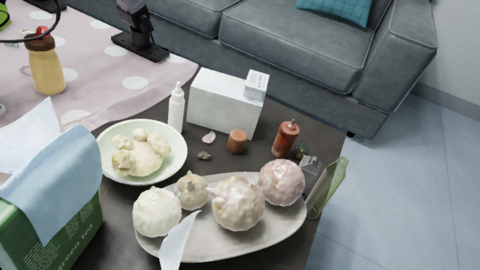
For the round bumpy ball near (244, 194), the width is 9.0 cm.
A gripper closing on the cream-coloured lumpy food near (130, 160) needs an opening of about 10.9 cm.
Measured point to point, the pomegranate near (280, 174) and the yellow drinking bottle near (42, 77) are 62.4 cm apart.
